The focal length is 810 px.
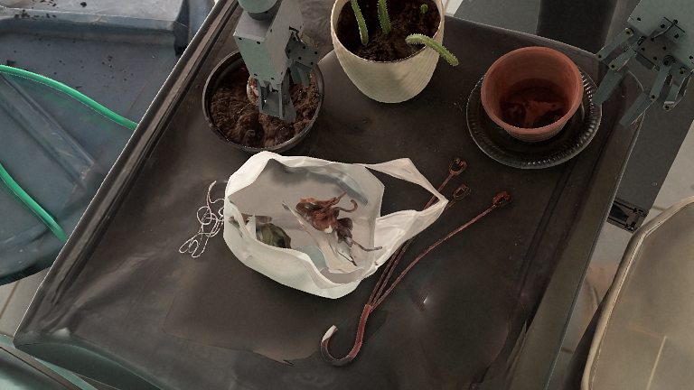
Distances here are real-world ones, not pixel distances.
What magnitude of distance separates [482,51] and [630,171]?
61.3cm

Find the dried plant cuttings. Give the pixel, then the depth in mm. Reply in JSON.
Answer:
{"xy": [325, 212], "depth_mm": 1028}

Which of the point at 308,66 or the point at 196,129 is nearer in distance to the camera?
the point at 308,66

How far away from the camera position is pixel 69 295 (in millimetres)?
1082

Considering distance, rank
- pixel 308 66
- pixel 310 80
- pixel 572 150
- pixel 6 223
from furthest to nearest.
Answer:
pixel 6 223 > pixel 310 80 > pixel 572 150 > pixel 308 66

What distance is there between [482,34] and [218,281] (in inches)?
21.00

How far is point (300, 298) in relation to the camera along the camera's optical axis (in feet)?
3.512

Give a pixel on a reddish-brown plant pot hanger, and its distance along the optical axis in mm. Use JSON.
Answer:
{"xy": [352, 354], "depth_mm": 1016}

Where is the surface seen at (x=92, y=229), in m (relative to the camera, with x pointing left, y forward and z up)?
(0.357, 1.130, -0.049)

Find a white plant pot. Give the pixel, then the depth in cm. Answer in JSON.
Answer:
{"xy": [398, 88], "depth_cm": 110.2}

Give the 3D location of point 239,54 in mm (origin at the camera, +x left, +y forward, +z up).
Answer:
(157, 1180, 206)

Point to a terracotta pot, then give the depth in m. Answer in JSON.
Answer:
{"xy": [518, 100], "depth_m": 1.131}

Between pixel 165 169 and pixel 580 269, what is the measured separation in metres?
0.596

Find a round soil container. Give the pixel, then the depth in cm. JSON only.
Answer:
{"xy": [234, 59], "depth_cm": 118.1}

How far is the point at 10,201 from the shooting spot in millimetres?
1501

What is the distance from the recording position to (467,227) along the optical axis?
1.087 m

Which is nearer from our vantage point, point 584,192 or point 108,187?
point 584,192

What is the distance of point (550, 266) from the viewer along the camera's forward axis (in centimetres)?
103.0

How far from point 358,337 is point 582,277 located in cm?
30.1

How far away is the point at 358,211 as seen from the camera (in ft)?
3.630

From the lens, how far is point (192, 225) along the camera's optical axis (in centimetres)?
113.6

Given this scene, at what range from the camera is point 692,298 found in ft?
3.527
